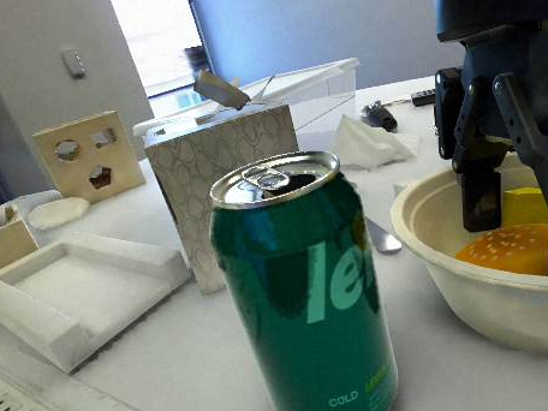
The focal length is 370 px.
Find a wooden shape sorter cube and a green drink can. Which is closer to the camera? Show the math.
Wooden shape sorter cube: pixel (120, 164), depth ≈ 68.1 cm
Green drink can: pixel (295, 208), depth ≈ 12.8 cm
Compare the depths: 12.8 < 68.1
Closer to the camera: green drink can
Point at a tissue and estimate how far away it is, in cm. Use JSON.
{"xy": [220, 95], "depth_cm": 29.8}
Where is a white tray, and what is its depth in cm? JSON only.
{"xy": [42, 297], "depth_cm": 35.4}
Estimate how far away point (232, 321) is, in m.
0.267
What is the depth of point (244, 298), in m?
0.142
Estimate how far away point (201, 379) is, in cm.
22.4
